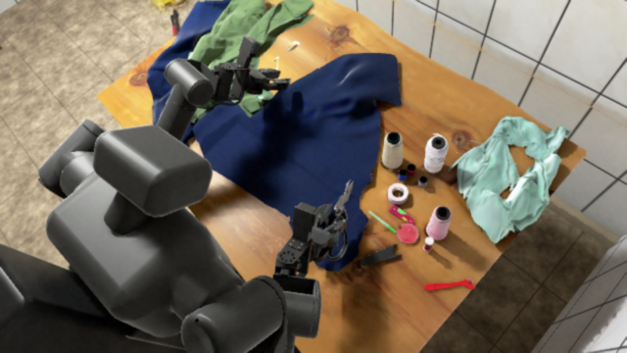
Question: Which one is closer to the lens, pixel (x=536, y=320) or the mint fabric at (x=477, y=176), in this image?
Answer: Should be the mint fabric at (x=477, y=176).

Question: I'm checking: the cream thread cone at (x=388, y=157) further than 57 centimetres from the camera? (yes/no)
Answer: yes

Question: is the camera less than 330 centimetres away from pixel (x=119, y=95)
(yes/no)
Answer: yes

